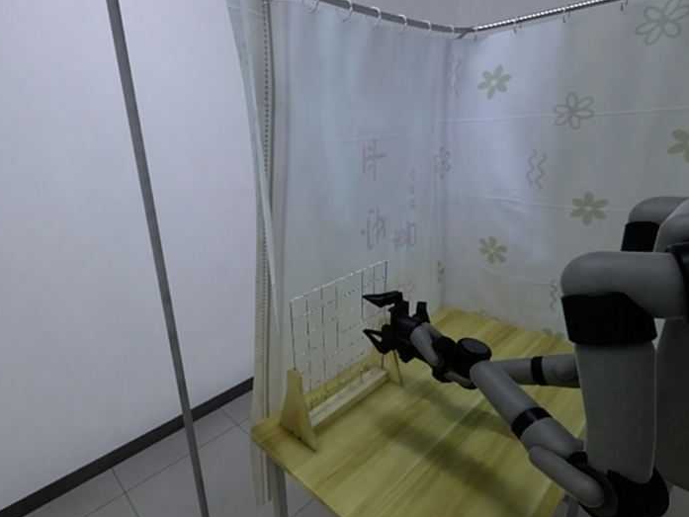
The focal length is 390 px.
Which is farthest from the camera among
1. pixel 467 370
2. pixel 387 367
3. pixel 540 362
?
pixel 387 367

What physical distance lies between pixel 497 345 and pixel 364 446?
26.43 inches

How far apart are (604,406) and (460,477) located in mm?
466

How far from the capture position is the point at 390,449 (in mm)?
943

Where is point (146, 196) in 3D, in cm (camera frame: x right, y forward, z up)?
(-42.1, 76.7, 12.9)

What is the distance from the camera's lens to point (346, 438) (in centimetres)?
96.8

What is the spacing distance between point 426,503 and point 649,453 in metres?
0.44

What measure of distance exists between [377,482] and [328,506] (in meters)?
0.12

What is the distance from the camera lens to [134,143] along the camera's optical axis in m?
0.73

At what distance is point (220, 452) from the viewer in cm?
181.5

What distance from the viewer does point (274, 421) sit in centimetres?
101.1

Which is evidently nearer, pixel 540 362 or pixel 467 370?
pixel 467 370

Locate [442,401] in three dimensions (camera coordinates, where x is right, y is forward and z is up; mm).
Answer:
(256, 1116, -400)

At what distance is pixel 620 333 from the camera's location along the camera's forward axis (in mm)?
508

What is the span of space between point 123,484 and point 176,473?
237 millimetres

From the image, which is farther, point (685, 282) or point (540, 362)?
point (540, 362)

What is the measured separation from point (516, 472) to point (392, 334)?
401 mm

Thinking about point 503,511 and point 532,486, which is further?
point 532,486

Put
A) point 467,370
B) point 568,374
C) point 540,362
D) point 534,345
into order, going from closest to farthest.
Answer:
point 467,370, point 568,374, point 540,362, point 534,345

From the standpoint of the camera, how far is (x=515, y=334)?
148.1 cm

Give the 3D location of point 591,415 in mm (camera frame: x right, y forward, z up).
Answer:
(304, 540, -201)

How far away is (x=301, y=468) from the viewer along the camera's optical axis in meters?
0.87

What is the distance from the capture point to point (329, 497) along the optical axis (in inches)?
31.77
